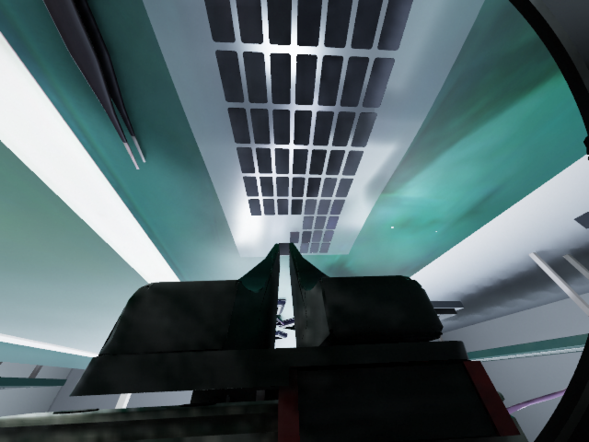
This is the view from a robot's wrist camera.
Question: From this vantage point, how far off is the white strip seen at (19, 101)? Write numbers in words.
Answer: eighty-seven millimetres

Question: Nearer to camera: the spot at pixel (96, 32), or the spot at pixel (341, 188)?
Answer: the spot at pixel (96, 32)

Question: Quick sanity check: the black tweezers seen at (87, 49) more than 49 millimetres out from the camera? Yes or no?
Answer: yes

Question: Is it more than 69 millimetres from the camera to the spot at pixel (213, 191)? Yes or no?
Answer: yes

Question: Of the spot at pixel (213, 5) and the spot at pixel (294, 149), which sits deeper in the scene?
Answer: the spot at pixel (294, 149)

Question: For this image, determine the depth of the spot at pixel (478, 51). Write numbers in words.
Answer: eighty-two millimetres

Question: Camera distance of the spot at pixel (102, 261)? Write numbers in words.
Answer: two hundred millimetres

